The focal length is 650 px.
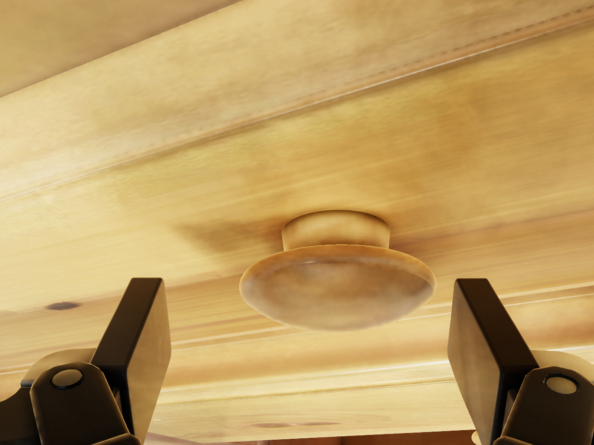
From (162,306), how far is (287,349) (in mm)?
131

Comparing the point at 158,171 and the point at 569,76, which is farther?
the point at 158,171

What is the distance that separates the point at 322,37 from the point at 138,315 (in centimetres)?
6.6

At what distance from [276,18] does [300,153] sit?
0.033m

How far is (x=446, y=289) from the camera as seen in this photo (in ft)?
0.659

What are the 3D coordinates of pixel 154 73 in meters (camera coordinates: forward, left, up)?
(0.112, 0.024, 0.026)

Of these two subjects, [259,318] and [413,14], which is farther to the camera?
[259,318]

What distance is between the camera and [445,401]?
0.318m

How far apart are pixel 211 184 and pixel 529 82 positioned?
0.218 feet

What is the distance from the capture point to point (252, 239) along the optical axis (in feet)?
0.546

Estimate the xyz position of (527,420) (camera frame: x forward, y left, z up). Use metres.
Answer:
(0.097, -0.034, -0.029)

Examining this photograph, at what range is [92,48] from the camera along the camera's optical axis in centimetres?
10.4

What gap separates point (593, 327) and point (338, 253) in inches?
4.90

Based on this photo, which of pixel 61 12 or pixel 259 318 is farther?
pixel 259 318

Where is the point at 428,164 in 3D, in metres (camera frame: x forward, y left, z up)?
(0.131, -0.026, 0.012)

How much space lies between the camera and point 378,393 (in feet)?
0.995

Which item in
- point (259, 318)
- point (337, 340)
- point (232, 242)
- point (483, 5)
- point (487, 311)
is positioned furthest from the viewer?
point (337, 340)

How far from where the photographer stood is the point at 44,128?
0.416 feet

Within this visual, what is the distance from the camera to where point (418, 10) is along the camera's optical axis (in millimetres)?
97

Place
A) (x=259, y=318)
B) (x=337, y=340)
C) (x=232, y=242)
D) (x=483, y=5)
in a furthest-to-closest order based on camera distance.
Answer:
(x=337, y=340)
(x=259, y=318)
(x=232, y=242)
(x=483, y=5)

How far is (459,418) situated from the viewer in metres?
0.364

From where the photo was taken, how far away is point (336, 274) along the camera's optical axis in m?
0.136

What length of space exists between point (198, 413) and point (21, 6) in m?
0.301
